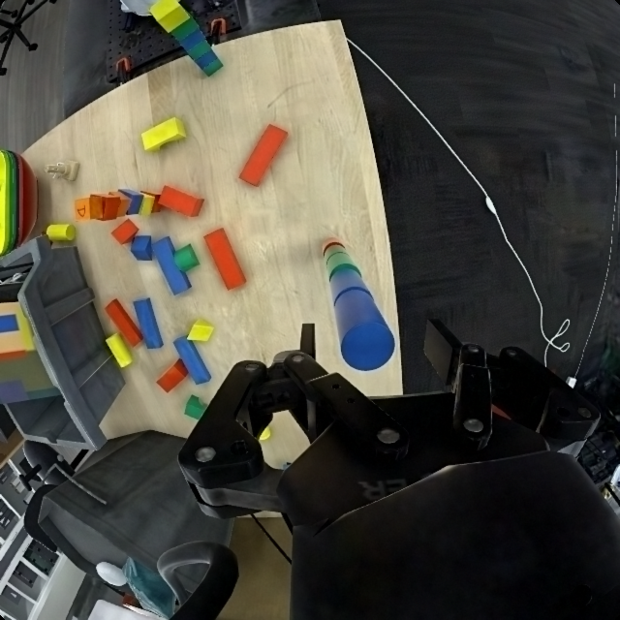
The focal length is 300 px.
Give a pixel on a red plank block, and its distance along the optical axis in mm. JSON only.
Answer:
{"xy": [219, 239], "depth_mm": 416}

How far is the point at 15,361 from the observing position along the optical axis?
0.322 metres

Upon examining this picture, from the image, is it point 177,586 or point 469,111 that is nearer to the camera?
point 177,586

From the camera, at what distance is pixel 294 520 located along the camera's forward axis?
0.194ft

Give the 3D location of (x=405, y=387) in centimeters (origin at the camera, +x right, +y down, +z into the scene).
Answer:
(52.1, 42.6, 154.3)

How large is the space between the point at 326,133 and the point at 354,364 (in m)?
0.356

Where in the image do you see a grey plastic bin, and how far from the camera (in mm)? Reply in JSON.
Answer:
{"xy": [61, 316], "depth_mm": 365}

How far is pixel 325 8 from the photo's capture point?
2.936 feet

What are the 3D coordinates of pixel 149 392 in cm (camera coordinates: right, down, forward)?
(-32.5, 16.8, 53.2)

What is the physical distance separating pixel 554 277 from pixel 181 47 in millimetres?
1919

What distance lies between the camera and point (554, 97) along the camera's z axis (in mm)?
956

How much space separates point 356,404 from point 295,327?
0.394m

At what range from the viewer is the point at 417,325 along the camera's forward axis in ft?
4.656

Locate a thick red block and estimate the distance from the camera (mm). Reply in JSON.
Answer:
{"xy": [174, 194], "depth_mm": 379}

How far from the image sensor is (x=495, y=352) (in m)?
1.466

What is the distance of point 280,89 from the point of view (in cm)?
35.3

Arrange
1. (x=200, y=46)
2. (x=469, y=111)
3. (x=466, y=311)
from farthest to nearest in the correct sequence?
(x=466, y=311) → (x=469, y=111) → (x=200, y=46)

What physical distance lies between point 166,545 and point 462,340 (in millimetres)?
1535

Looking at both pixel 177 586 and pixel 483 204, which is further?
pixel 483 204

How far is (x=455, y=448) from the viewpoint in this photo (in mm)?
71
